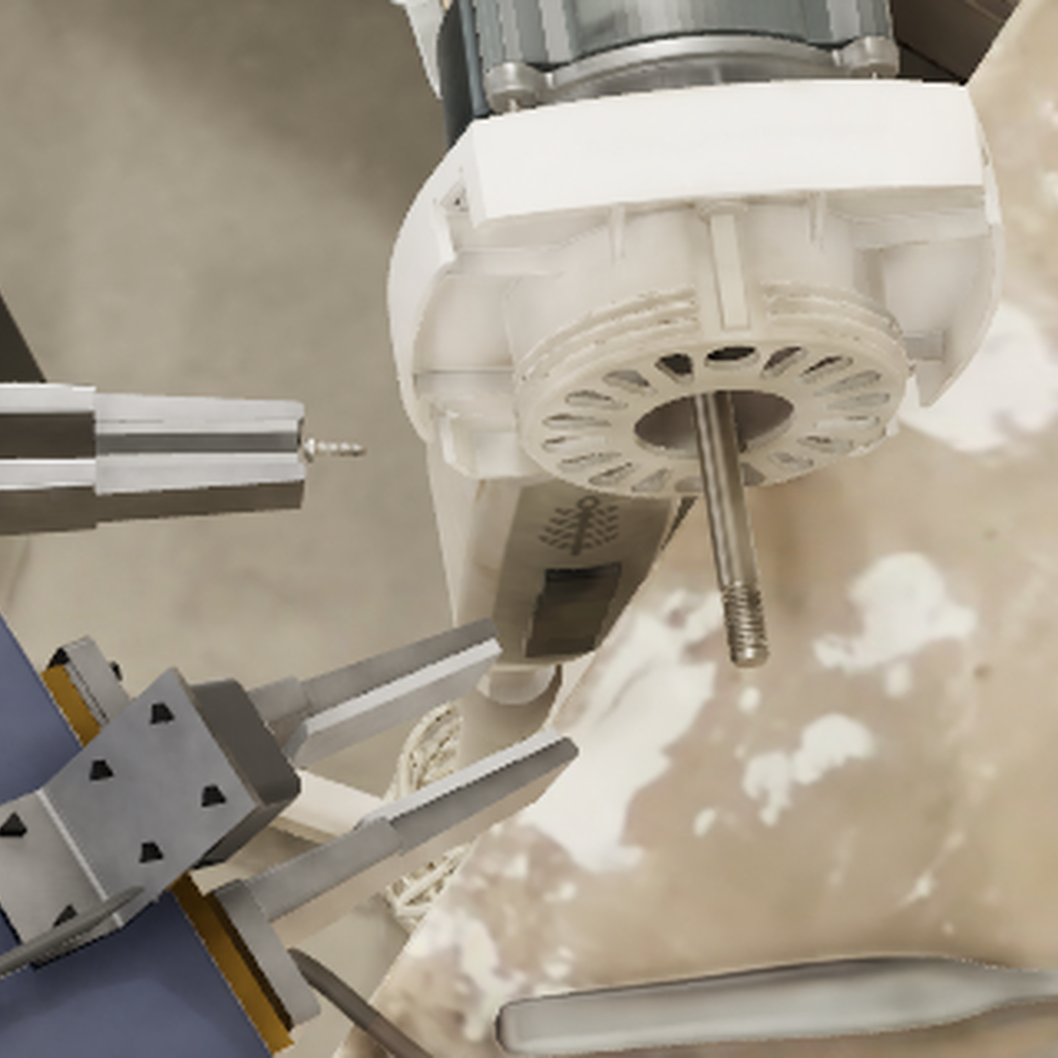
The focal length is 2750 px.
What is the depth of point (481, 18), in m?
0.54
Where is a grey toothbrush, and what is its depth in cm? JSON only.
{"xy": [894, 980], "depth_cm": 62.9}
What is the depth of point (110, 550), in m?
1.55
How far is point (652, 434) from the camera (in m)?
0.58
